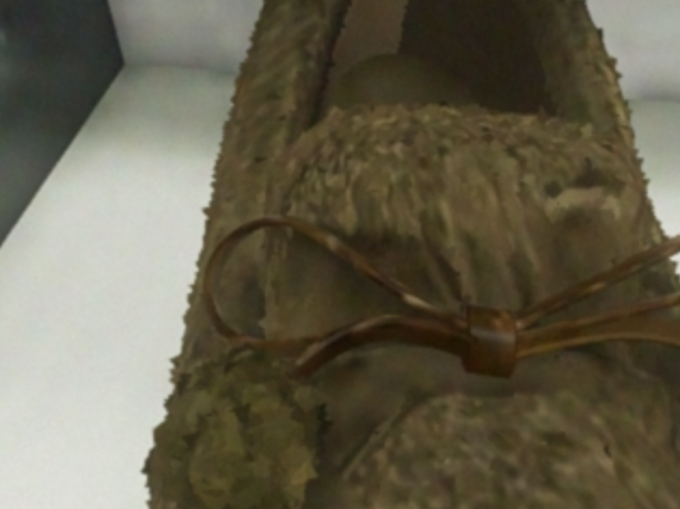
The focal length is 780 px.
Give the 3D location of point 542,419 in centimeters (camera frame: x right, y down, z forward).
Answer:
(2.5, 2.0, 9.3)

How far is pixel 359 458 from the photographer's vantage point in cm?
9.3

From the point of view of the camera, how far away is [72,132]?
0.250 metres

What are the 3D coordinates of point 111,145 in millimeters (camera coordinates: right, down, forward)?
(-71, -34, 248)

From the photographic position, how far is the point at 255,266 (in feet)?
0.409

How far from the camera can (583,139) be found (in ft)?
0.357

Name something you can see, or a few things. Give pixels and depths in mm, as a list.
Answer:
- brown plush slipper (443, 376): 98 mm

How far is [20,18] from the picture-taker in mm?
217

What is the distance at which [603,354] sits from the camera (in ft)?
0.330

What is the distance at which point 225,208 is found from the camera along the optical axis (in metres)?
0.132

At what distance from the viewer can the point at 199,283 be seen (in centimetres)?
12.7
